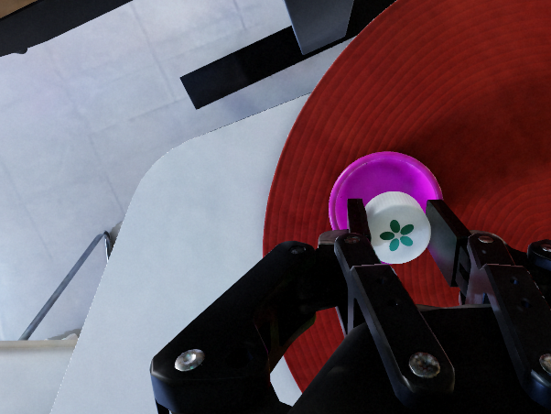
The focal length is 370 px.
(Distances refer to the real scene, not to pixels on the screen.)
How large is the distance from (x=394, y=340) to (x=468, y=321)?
0.03 metres

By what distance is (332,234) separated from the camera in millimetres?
138

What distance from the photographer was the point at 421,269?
223 millimetres

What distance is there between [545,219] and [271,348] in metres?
0.20

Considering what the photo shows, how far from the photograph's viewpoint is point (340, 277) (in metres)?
0.12

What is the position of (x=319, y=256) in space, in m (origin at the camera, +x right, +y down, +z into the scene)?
(0.016, 0.016, 0.125)

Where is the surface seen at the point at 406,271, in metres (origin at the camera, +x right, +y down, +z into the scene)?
(0.084, 0.040, 0.225)

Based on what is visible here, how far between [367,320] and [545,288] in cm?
7.0

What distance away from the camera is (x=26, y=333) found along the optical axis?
74.0 centimetres

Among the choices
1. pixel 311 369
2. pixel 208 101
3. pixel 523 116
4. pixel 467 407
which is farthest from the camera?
pixel 208 101

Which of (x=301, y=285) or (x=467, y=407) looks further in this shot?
(x=301, y=285)

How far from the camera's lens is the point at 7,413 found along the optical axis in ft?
2.01

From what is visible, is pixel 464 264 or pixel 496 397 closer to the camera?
pixel 496 397

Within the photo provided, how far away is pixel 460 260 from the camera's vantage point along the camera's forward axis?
4.90 inches

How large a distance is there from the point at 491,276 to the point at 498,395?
0.107 ft

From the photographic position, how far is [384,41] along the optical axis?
0.20 metres

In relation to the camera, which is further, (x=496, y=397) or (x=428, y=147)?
(x=428, y=147)

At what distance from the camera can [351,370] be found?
3.09 inches

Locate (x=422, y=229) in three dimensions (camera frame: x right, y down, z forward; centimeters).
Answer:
(6.4, 1.0, 15.3)

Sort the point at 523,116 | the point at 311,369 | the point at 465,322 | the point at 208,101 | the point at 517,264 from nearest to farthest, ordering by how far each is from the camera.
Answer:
the point at 465,322 → the point at 517,264 → the point at 523,116 → the point at 311,369 → the point at 208,101

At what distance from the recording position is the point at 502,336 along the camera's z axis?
0.08 m

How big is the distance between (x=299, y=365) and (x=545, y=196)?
18.9 cm
